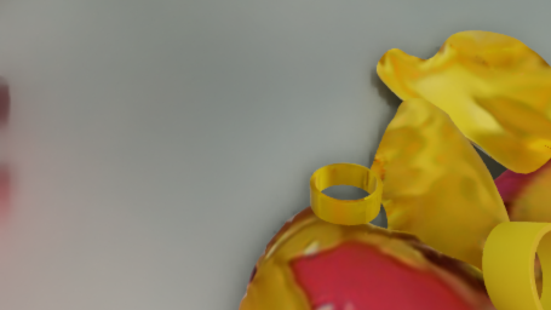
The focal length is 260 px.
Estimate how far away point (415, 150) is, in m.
0.098
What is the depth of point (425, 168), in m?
0.097
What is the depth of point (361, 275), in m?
0.071
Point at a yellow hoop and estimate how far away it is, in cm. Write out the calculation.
Location: (344, 216)
Opposite edges: (310, 193), (382, 193)
Apparent size = 382 - 310 = 72 px
True size ~ 2.3 cm
Depth = focal length * true size / apparent size = 260 * 2.3 / 72 = 8.3 cm
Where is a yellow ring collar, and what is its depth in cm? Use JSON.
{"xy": [506, 250], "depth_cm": 6.2}
